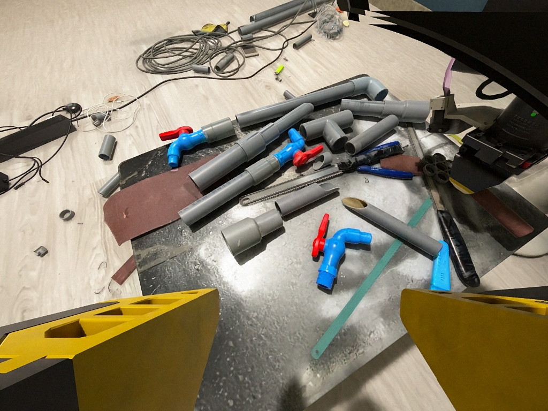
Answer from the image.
Operator: How far into the scene is the surface at <327, 180>, counting from the camera (centimetres)? Answer in JSON.
Robot: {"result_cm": 35.7}
Operator: The surface at <234, 161>: how much farther than the green strip at pixel <369, 283> (centimetres)? Answer in JSON.
Robot: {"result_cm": 6.6}
Operator: Between the surface at <474, 170> and the surface at <412, 166>, what's closest to the camera? Answer in JSON.
Robot: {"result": "surface at <474, 170>"}
